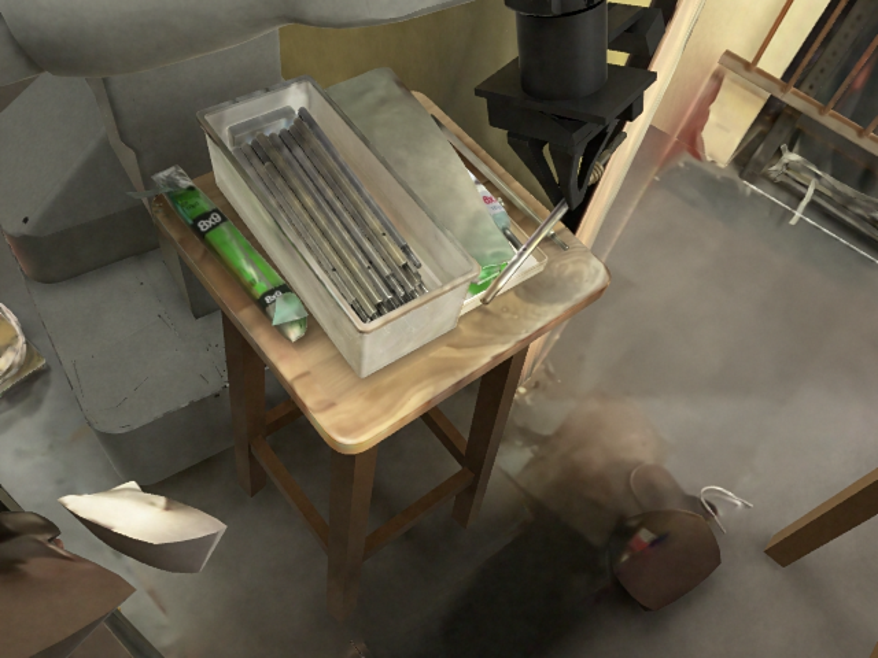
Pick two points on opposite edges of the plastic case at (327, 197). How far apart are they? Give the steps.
Actual size: about 27.3 cm
Endpoints: (250, 93), (432, 339)
Size in pixels = sqrt((432 - 250)^2 + (339 - 93)^2) = 306 px
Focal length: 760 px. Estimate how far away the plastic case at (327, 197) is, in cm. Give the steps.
Depth = focal length * actual size / size in pixels = 760 * 27.3 / 306 = 67.8 cm
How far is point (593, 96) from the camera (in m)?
0.484
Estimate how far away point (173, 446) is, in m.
1.106
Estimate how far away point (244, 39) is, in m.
0.460
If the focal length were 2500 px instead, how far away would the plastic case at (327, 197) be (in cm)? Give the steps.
Depth = focal length * actual size / size in pixels = 2500 * 27.3 / 306 = 223.0 cm
